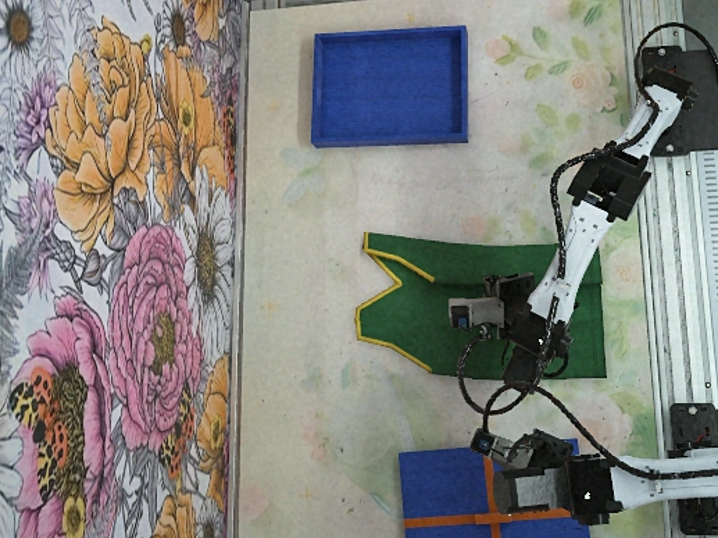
The range from the camera to the box is 1.91 m.
Width-wise, the box comes in at 0.29 m.
